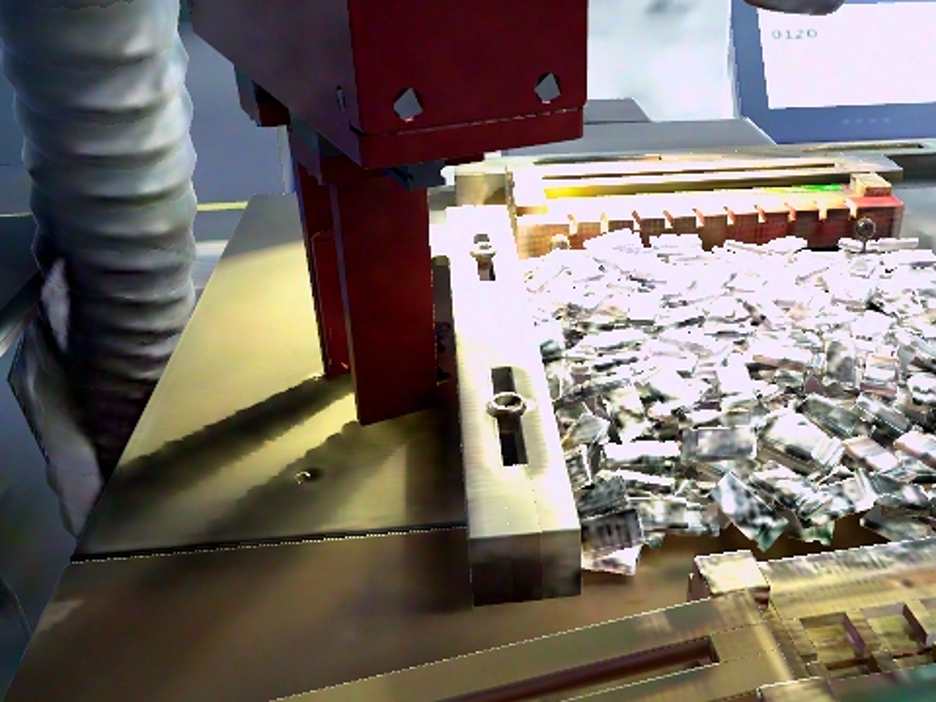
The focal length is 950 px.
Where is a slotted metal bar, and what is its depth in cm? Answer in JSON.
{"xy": [523, 556], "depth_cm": 19.1}
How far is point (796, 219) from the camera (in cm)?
35.6
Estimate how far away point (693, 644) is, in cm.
16.2
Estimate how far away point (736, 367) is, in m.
0.239
